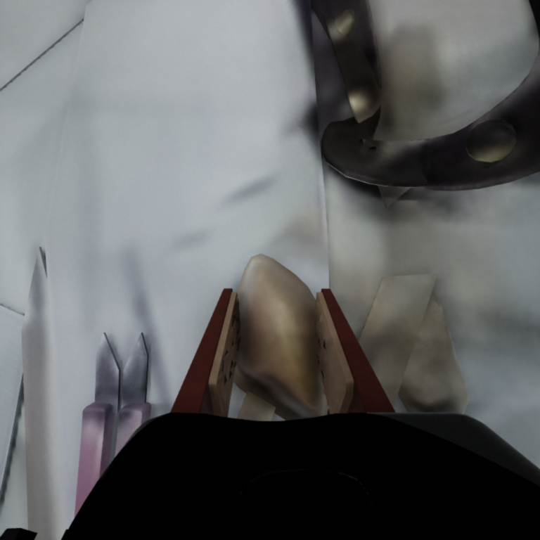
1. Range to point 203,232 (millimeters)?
Somewhere near 105 millimeters.
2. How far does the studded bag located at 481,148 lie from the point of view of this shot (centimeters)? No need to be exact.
Its depth is about 7 centimeters.
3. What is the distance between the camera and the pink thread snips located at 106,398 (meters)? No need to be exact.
About 0.09 meters from the camera.
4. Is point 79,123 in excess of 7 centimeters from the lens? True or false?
True.
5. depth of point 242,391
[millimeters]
97 millimeters or so.
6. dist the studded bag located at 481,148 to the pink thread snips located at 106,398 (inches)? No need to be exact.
My estimate is 7 inches.
